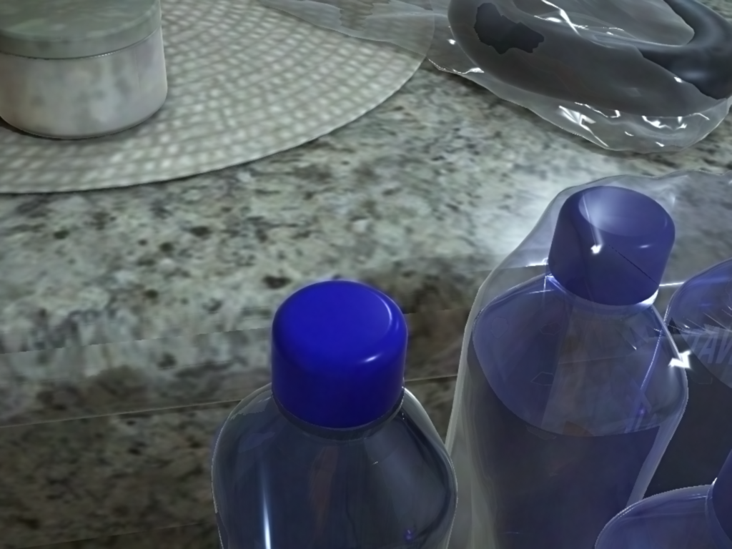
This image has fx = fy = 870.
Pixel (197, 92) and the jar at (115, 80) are 52 millimeters apart.
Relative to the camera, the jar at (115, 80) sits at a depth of 340 millimeters.
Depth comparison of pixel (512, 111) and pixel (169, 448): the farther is pixel (512, 111).
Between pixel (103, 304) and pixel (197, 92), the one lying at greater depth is pixel (197, 92).
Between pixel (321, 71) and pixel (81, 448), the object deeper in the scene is pixel (321, 71).
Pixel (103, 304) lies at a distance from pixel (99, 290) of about 7 millimeters.
